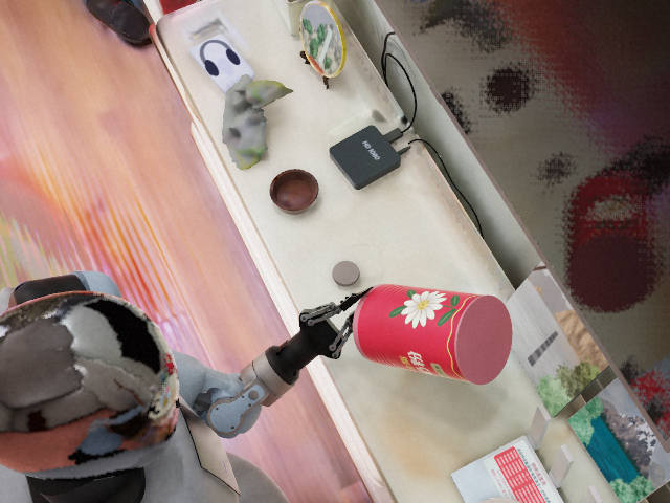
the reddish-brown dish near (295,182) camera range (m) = 1.77
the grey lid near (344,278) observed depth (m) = 1.66
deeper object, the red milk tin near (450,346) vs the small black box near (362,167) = small black box
